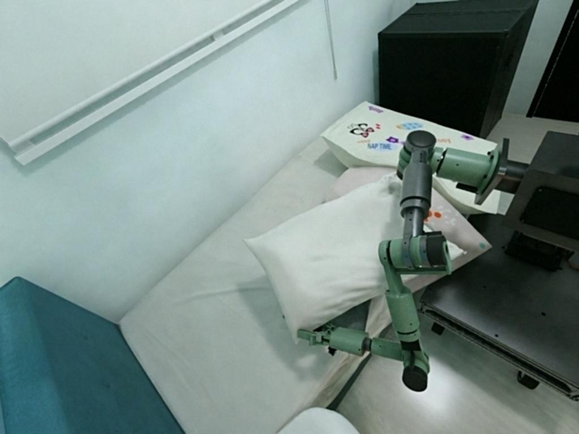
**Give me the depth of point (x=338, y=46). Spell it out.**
one thousand seven hundred fifty-six millimetres

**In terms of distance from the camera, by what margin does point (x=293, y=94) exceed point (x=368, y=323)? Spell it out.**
five hundred fifty-nine millimetres

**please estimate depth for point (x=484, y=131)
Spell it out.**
one thousand nine hundred seventy millimetres

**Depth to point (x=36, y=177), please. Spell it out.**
nine hundred twenty-one millimetres

